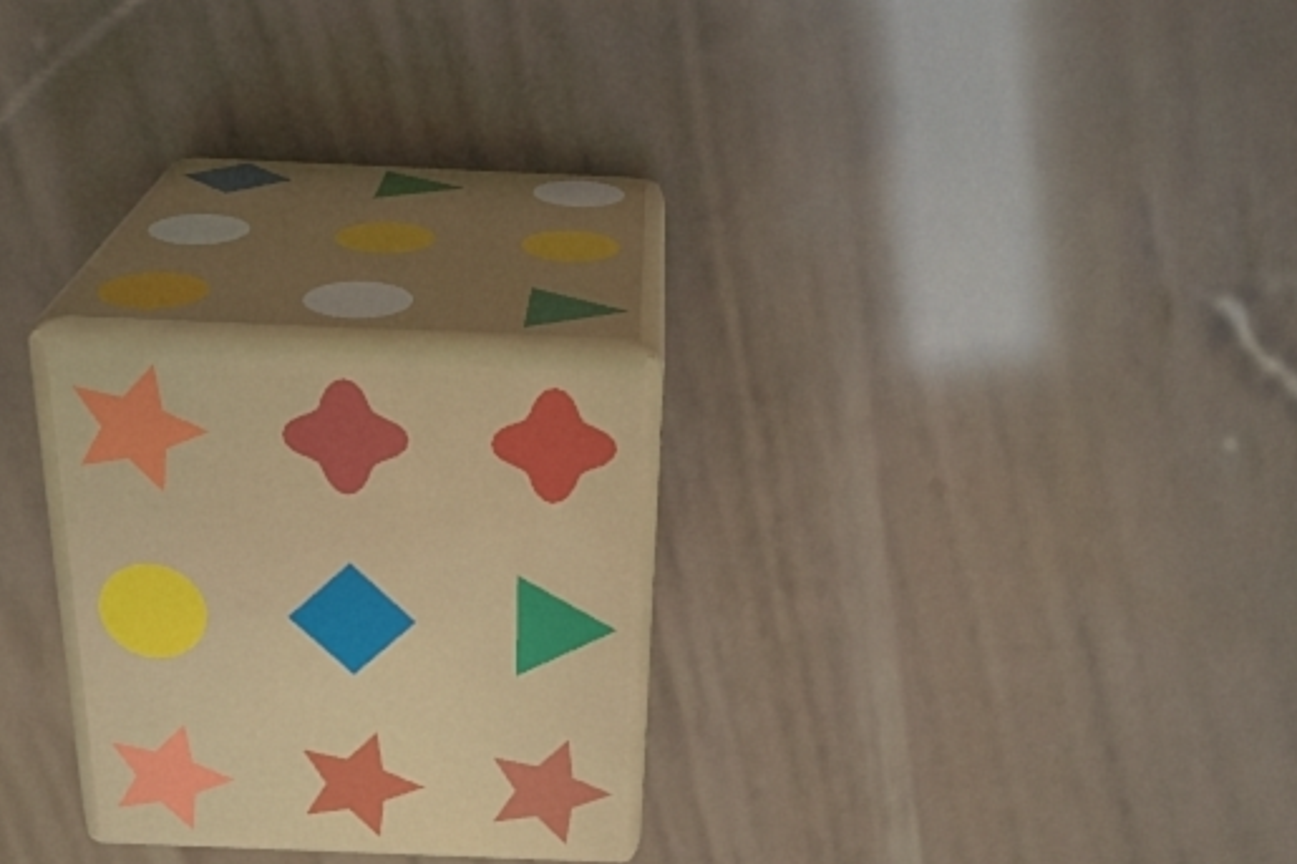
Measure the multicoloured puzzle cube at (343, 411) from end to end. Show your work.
True size ≈ 7.5 cm
Opposite edges: (326, 851), (353, 166)
Size in the image = √((353 - 326)² + (851 - 166)²) = 686 px
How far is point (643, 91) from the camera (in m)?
0.213
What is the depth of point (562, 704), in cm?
18.3
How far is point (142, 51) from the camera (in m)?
0.211
